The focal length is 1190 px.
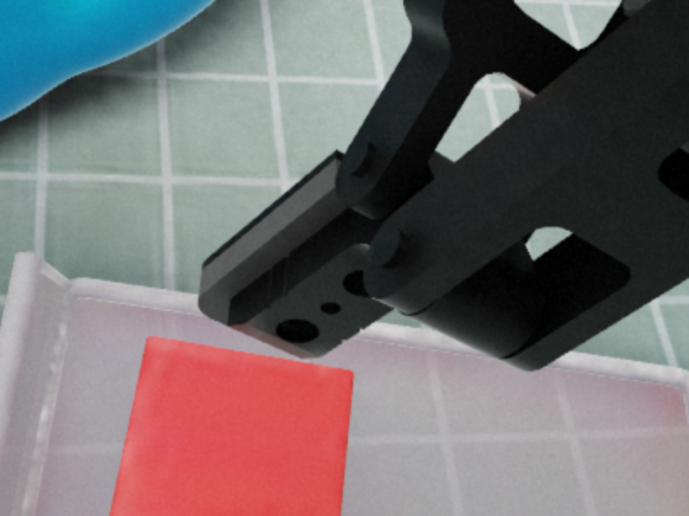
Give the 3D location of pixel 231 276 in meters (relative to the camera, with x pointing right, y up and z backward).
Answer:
(-0.017, -0.003, -0.177)

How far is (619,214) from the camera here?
12.5 cm

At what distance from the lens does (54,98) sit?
0.392 m

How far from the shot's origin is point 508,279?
14.1cm

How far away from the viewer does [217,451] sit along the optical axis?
10.36 inches

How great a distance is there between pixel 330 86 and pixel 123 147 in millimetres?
76

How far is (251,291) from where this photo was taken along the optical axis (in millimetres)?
177

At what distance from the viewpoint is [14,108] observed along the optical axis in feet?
1.200

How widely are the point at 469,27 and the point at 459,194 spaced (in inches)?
0.94

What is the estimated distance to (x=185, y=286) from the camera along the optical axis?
353mm

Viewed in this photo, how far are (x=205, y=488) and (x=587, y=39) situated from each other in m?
0.263

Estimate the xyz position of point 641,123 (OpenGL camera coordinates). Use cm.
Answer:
(2.8, 1.3, -11.6)

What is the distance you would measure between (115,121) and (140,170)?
2.2 centimetres

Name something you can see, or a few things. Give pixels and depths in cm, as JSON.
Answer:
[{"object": "red cube", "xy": [214, 471], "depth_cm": 26.0}]

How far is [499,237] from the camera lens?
0.128 meters
